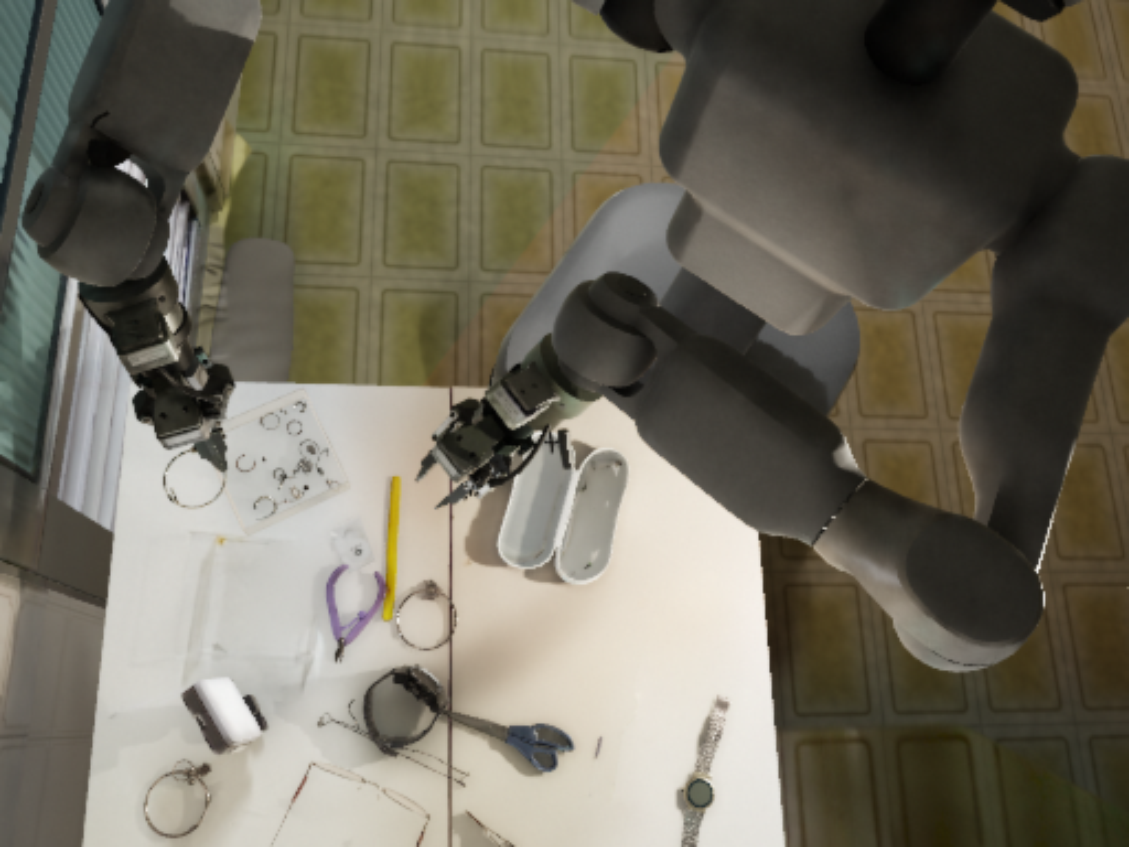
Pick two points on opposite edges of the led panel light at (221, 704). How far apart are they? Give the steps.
Real size ≈ 7.5 cm
Opposite edges: (207, 679), (246, 747)
Apparent size = √((246 − 207)² + (747 − 679)²) = 78 px
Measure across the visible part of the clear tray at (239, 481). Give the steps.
Real size ≈ 12.8 cm
Opposite edges: (251, 410), (299, 513)
Apparent size = √((299 − 251)² + (513 − 410)²) = 114 px
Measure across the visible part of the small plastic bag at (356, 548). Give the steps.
Real size ≈ 5.3 cm
Opposite edges: (344, 524), (365, 566)
Apparent size = √((365 − 344)² + (566 − 524)²) = 47 px
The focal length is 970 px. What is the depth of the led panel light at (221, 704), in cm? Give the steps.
Distance = focal length × real size ÷ apparent size = 970 × 7.5 ÷ 78 = 93.3 cm
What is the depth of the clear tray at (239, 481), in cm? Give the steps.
Distance = focal length × real size ÷ apparent size = 970 × 12.8 ÷ 114 = 108.9 cm
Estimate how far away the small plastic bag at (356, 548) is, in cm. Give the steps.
Distance = focal length × real size ÷ apparent size = 970 × 5.3 ÷ 47 = 109.4 cm
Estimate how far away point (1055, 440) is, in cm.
73.5
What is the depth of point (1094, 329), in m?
0.763
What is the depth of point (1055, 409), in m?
0.738
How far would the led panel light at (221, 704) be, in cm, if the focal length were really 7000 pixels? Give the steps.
Distance = focal length × real size ÷ apparent size = 7000 × 7.5 ÷ 78 = 673.1 cm
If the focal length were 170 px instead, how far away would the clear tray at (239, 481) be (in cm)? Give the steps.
Distance = focal length × real size ÷ apparent size = 170 × 12.8 ÷ 114 = 19.1 cm
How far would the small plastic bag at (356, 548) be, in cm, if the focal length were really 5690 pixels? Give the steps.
Distance = focal length × real size ÷ apparent size = 5690 × 5.3 ÷ 47 = 641.6 cm
